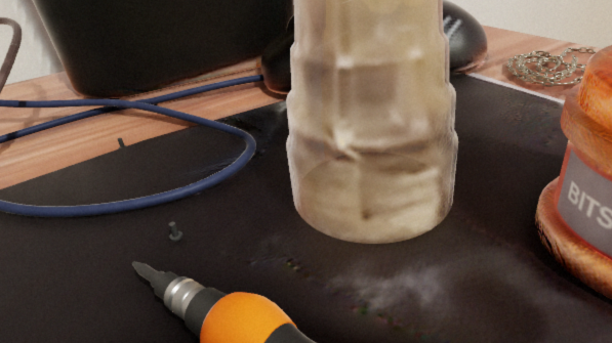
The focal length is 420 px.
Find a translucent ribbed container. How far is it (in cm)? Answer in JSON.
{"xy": [362, 23], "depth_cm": 9.6}
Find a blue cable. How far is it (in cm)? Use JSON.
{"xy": [251, 147], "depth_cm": 17.2}
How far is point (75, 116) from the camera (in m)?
0.23
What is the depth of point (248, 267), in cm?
11.8
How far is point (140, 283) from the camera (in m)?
0.12
